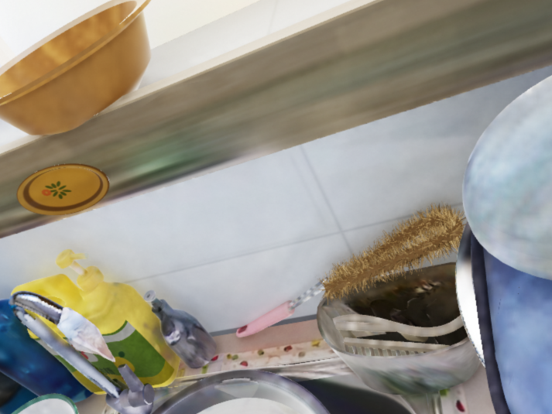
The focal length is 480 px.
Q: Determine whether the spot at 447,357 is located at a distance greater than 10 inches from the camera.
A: Yes.
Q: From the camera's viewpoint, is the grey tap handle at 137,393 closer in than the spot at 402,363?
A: No.
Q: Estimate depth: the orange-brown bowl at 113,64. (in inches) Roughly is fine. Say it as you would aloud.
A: Eighteen inches.
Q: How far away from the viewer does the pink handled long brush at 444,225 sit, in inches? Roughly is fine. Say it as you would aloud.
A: Twenty inches.
